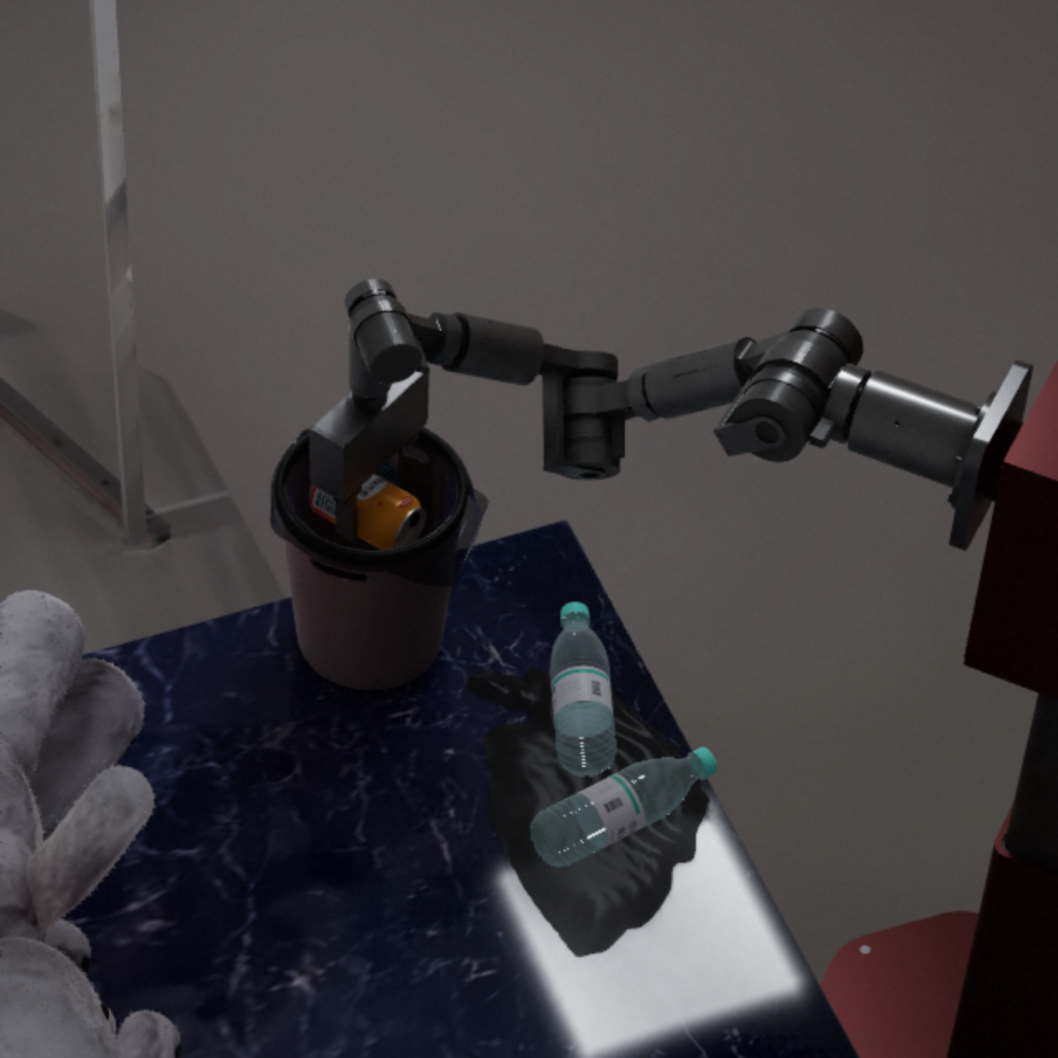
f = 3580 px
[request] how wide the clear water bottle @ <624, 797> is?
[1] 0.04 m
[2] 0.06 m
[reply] 2
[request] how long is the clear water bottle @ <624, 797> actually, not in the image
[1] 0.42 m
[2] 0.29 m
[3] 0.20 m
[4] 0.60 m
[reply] 3
